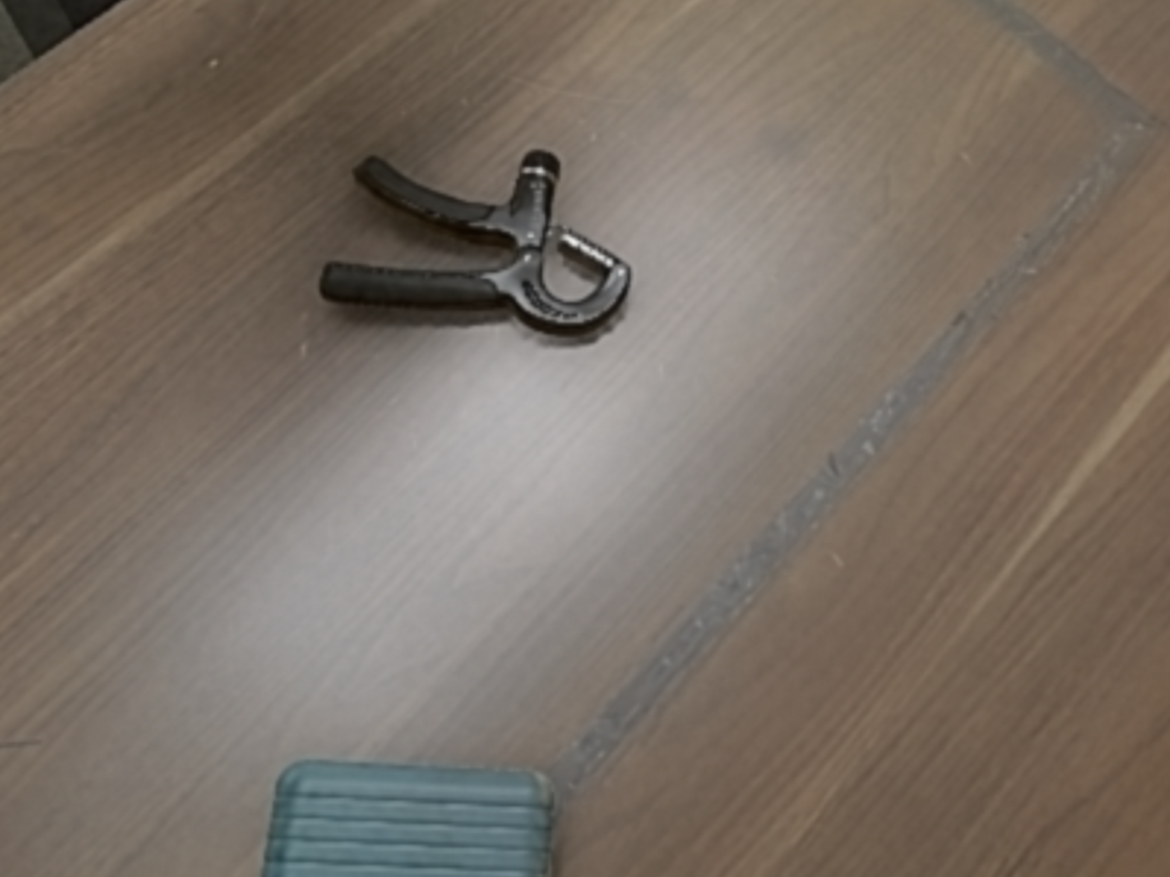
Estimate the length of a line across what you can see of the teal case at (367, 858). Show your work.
True size ≈ 11.8 cm
Edges: (264, 853), (550, 868)
Size in the image = √((550 - 264)² + (868 - 853)²) = 286 px
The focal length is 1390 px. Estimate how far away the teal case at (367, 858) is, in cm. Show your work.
Distance from the camera = focal length · true size / size in the image = 1390 · 11.8 / 286 = 57.3 cm
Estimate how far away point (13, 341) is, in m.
0.686
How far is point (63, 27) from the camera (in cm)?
112.9
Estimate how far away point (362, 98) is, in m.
0.765
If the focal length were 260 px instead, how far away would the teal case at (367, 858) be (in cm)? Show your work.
Distance from the camera = focal length · true size / size in the image = 260 · 11.8 / 286 = 10.7 cm
